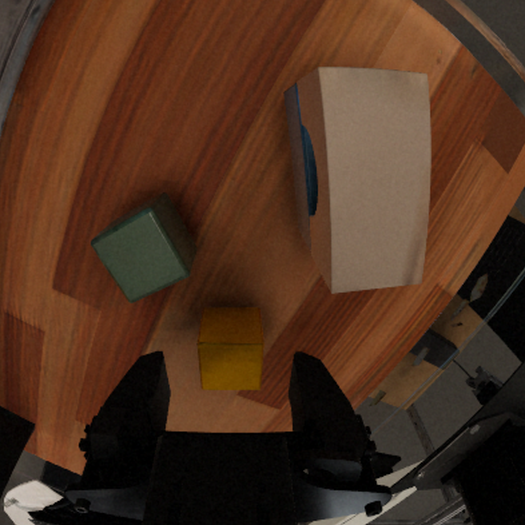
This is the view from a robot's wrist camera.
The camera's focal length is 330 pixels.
### What's the lateral misalignment of the point at (321, 19) relative to the jaws? Answer in centimetres.
Laterally, the point at (321, 19) lies away from the gripper tips by 3.7 cm right.

### alignment move for the point at (444, 74)? Answer in centimetres.
Before approaching the point at (444, 74), the arm must first move 9.5 cm right and 13.3 cm up.

### Is the gap between the fingertips and the point at (63, 265) smaller than 7 cm?
No.

